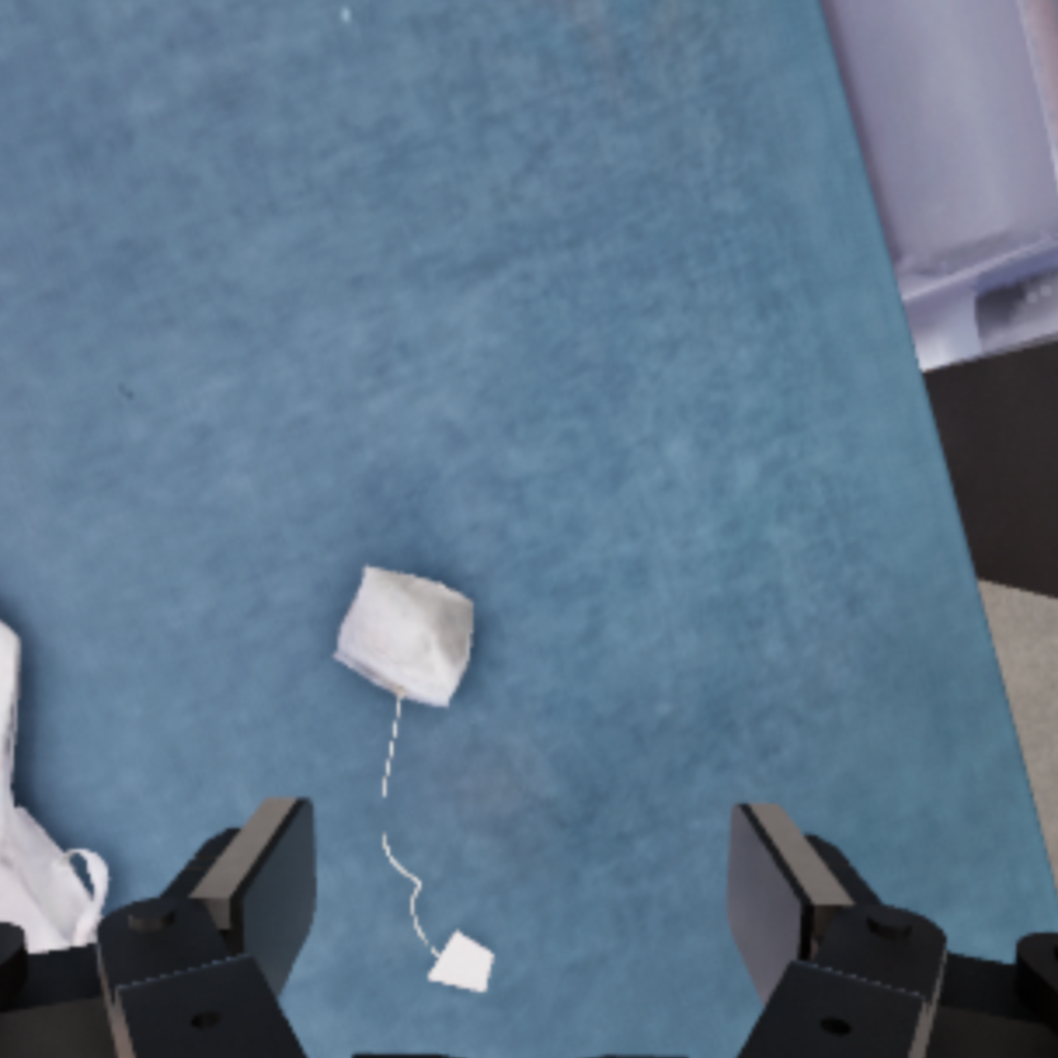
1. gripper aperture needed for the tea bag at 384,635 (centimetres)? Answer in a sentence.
I'd put it at 4.6 cm.
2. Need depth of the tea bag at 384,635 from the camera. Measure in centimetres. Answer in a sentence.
The tea bag at 384,635 sits about 32.4 cm away.
